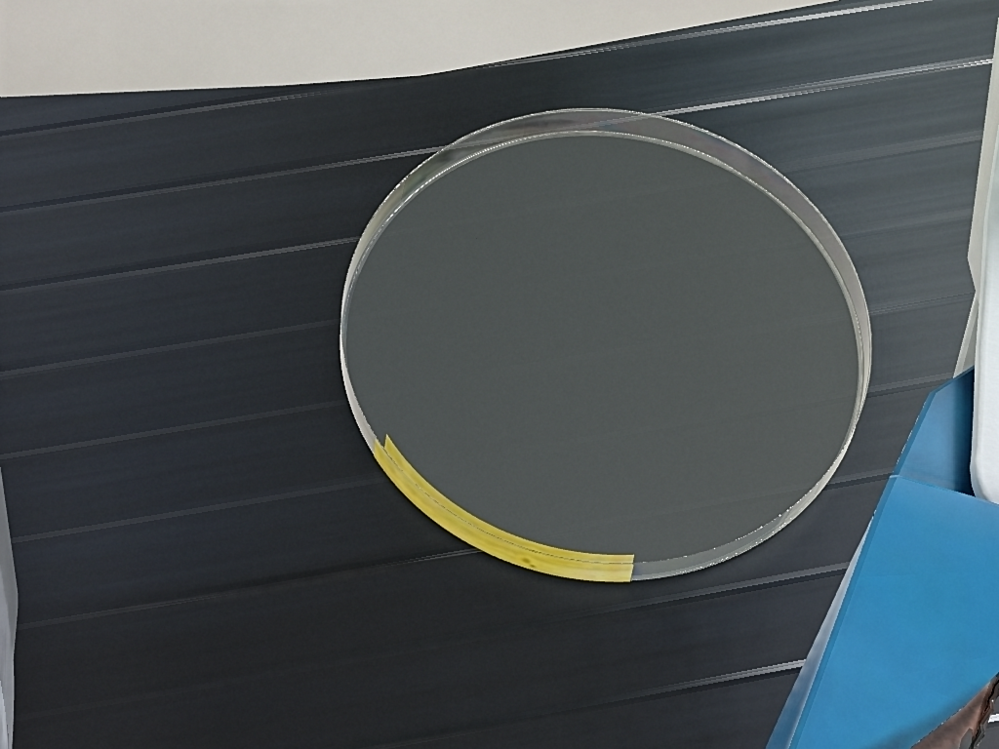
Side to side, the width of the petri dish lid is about 9.3 cm.
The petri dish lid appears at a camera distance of 58.5 cm.
